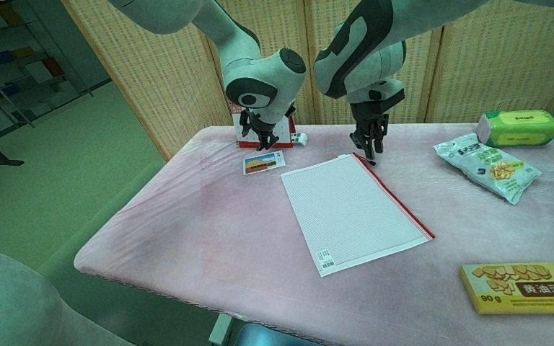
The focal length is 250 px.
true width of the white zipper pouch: 10 inches.
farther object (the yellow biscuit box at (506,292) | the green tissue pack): The green tissue pack.
